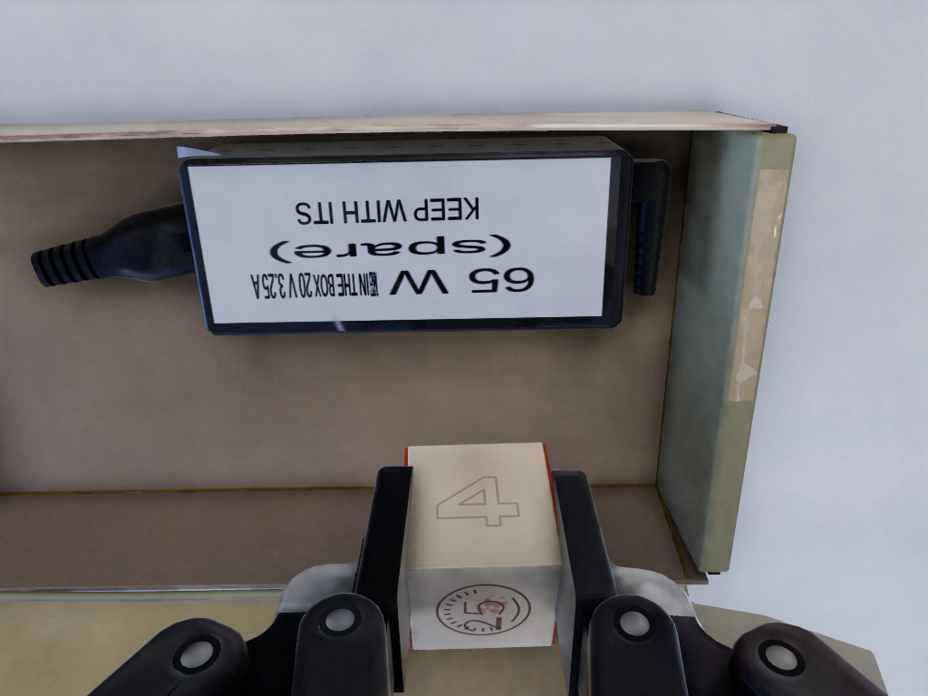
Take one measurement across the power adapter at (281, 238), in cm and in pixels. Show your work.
Real size ≈ 15.4 cm
Edges: (70, 242), (663, 231)
Size in pixels = √((663 - 70)² + (242 - 231)²) = 593 px
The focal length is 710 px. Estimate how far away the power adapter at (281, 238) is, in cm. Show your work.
Depth = focal length · real size / size in pixels = 710 · 15.4 / 593 = 18.4 cm
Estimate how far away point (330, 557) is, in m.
0.208
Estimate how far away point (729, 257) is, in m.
0.168
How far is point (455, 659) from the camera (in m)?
0.186
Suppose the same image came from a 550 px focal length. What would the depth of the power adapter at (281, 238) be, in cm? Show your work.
Depth = focal length · real size / size in pixels = 550 · 15.4 / 593 = 14.3 cm
